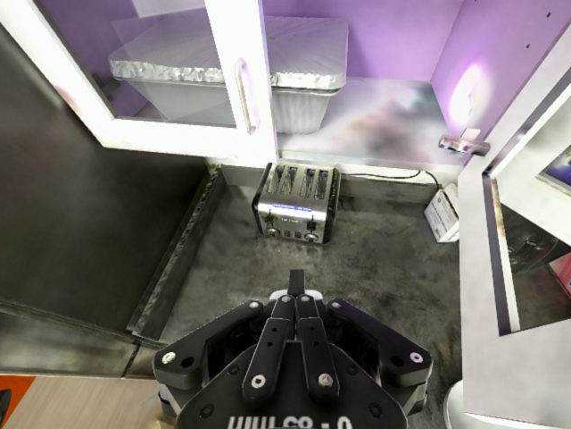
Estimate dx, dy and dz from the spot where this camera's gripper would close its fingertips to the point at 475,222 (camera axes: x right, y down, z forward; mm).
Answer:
(252, -44, 111)

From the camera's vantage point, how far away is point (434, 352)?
635mm

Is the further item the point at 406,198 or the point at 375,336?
the point at 406,198

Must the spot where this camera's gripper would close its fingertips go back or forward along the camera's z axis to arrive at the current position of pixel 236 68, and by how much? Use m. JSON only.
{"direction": "forward", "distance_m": 0.119}

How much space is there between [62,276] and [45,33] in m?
0.402

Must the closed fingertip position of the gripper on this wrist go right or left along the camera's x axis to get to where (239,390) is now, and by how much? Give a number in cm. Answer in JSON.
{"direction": "left", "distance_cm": 2.8}

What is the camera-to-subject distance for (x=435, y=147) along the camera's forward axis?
0.436 m

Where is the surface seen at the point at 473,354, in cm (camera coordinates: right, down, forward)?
(20.0, 14.7, 23.3)

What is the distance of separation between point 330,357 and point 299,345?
19 mm

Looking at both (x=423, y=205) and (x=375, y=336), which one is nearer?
(x=375, y=336)

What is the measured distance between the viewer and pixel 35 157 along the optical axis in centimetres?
42.1

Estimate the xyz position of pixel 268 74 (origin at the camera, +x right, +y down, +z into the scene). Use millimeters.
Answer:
(-22, -200, 339)

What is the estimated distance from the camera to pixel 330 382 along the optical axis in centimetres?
8.6

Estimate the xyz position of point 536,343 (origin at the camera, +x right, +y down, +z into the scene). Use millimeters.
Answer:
(194, 99, 165)

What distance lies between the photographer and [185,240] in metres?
0.800

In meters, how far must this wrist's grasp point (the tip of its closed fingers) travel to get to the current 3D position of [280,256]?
0.665

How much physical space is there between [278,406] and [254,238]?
824mm

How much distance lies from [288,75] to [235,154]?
0.564ft

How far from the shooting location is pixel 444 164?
40.7cm

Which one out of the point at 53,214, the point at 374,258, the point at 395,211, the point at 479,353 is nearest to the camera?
the point at 479,353

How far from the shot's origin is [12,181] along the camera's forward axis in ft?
1.297

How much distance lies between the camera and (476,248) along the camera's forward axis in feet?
0.925

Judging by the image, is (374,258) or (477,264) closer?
(477,264)

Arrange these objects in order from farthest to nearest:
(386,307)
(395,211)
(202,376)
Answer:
(395,211) → (386,307) → (202,376)

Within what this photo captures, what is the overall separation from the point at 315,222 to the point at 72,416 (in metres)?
1.713

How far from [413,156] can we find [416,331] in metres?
0.539

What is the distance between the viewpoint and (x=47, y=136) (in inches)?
17.10
